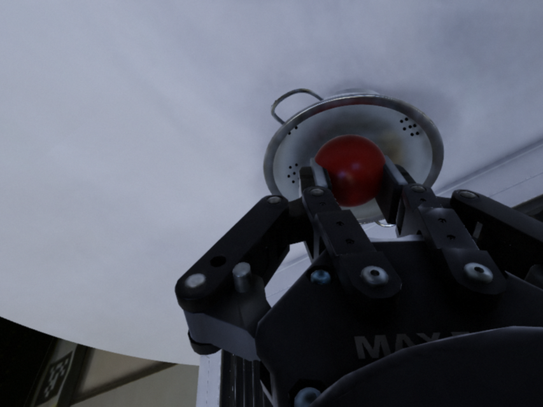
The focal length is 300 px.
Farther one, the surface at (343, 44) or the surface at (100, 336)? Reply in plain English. Comparing the surface at (343, 44) with the surface at (100, 336), the object at greater depth is the surface at (100, 336).
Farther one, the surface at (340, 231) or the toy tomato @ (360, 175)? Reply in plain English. Comparing the surface at (340, 231) with the toy tomato @ (360, 175), the object at greater depth is the toy tomato @ (360, 175).
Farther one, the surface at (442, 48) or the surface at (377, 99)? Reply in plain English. Comparing the surface at (442, 48) with the surface at (377, 99), the object at greater depth is the surface at (442, 48).
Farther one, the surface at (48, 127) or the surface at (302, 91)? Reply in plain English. Comparing the surface at (48, 127) with the surface at (302, 91), the object at greater depth is the surface at (48, 127).
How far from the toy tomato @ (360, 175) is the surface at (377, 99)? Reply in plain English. In the real scene, the surface at (377, 99) and the toy tomato @ (360, 175) are separated by 35 millimeters, point to point.
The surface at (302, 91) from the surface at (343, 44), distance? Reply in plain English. As the crow flies, the surface at (302, 91) to the surface at (343, 44) is 68 millimeters.
